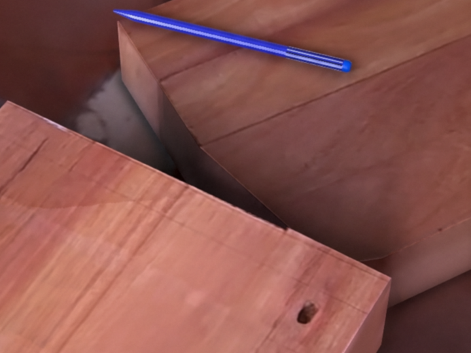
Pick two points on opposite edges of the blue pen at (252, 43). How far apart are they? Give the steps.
Real size ≈ 14.3 cm
Edges: (113, 10), (351, 67)
Size in the image = √((351 - 113)² + (67 - 10)²) = 245 px
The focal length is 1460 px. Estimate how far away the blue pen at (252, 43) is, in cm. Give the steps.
Depth = focal length × real size / size in the image = 1460 × 14.3 / 245 = 85.2 cm
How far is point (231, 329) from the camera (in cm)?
64.7
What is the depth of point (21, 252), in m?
0.679
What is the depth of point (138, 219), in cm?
68.8
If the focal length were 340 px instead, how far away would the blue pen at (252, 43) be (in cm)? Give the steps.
Depth = focal length × real size / size in the image = 340 × 14.3 / 245 = 19.8 cm
